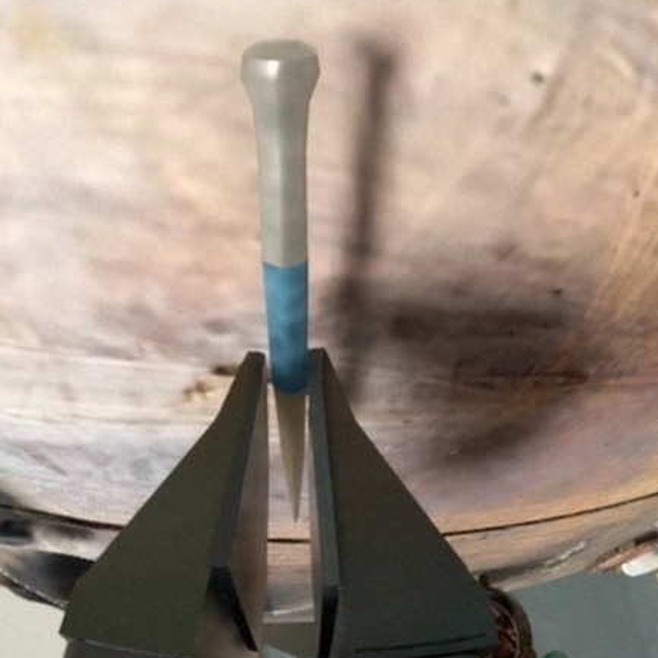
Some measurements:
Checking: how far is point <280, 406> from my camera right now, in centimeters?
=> ~12.4 centimeters
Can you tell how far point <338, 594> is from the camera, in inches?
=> ~2.6 inches
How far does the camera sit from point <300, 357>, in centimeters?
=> ~10.8 centimeters
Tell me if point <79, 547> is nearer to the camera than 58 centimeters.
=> yes
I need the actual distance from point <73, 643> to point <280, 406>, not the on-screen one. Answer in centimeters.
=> ~8.1 centimeters
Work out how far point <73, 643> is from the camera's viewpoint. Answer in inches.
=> ~2.0 inches
